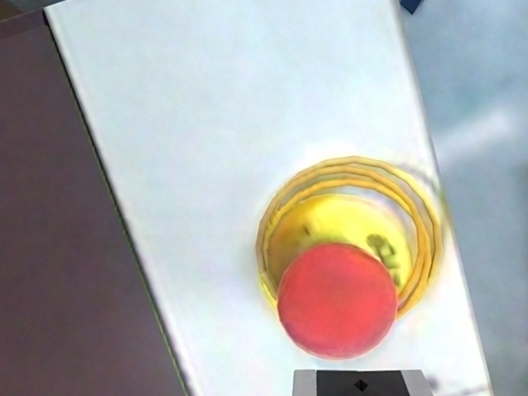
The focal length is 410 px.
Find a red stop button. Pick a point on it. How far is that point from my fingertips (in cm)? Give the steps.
Where the fingertips would meet: at (355, 393), depth ≈ 9.9 cm
Red stop button: at (328, 284), depth ≈ 14.3 cm
Ahead = object depth - fingertip depth = 14.3 - 9.9 = 4.4 cm
Right of the fingertips ≈ -0.5 cm
Down from the fingertips ≈ -1.7 cm
Total distance = √(ahead² + right² + down²) = √(4.4² + (-0.5)² + (-1.7)²) = 4.7 cm
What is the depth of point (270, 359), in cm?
18.6
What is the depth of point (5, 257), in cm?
17.8
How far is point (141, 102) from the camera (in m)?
0.167
